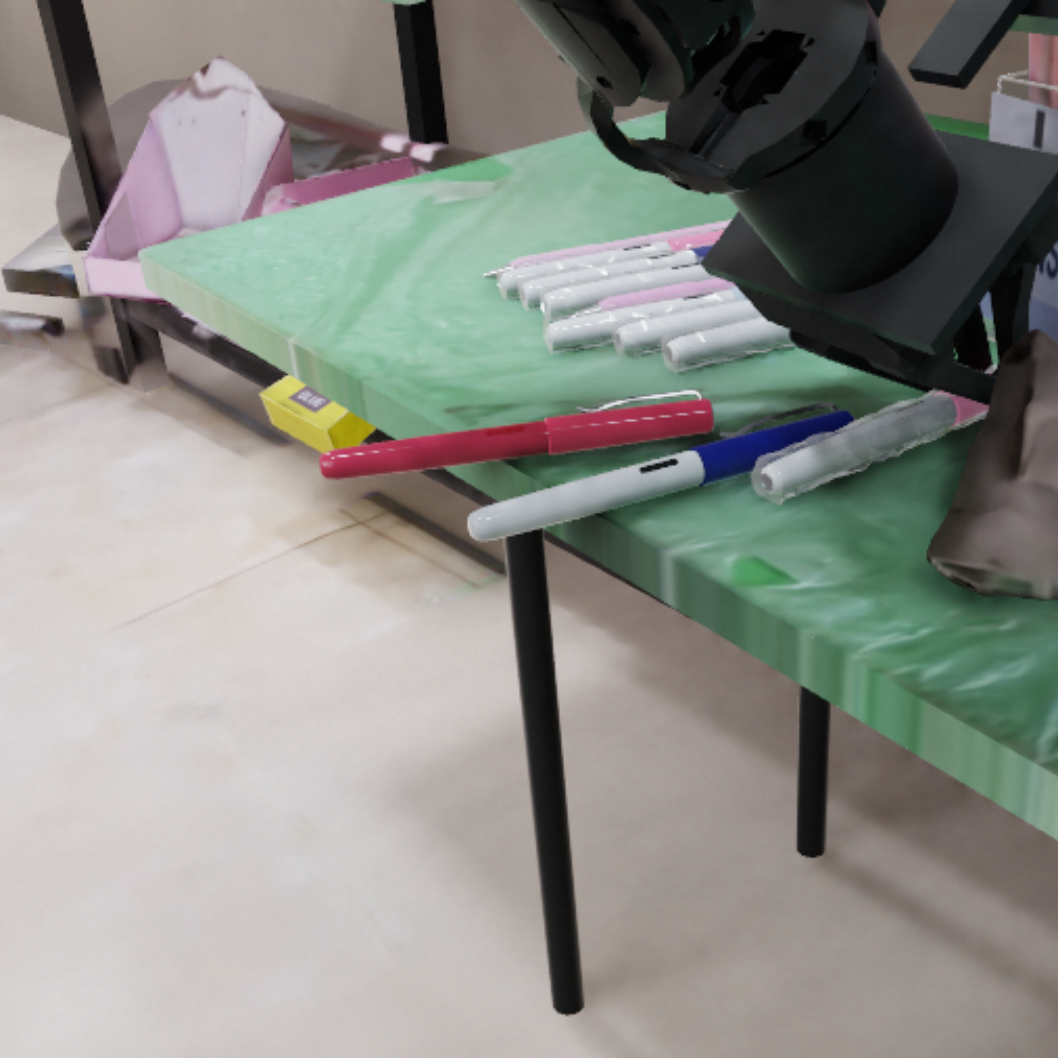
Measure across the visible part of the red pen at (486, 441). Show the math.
Real span ≈ 13.8 cm
Edge pixels: (319, 466), (713, 408)
Span in pixels = √((713 - 319)² + (466 - 408)²) = 398 px
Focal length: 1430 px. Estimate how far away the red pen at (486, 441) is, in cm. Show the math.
Depth = focal length · real span / span in pixels = 1430 · 13.8 / 398 = 49.6 cm
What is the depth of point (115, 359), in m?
2.047
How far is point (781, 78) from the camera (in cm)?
40.4
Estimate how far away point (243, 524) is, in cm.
157.3
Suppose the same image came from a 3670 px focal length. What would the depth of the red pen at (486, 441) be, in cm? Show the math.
Depth = focal length · real span / span in pixels = 3670 · 13.8 / 398 = 127.3 cm
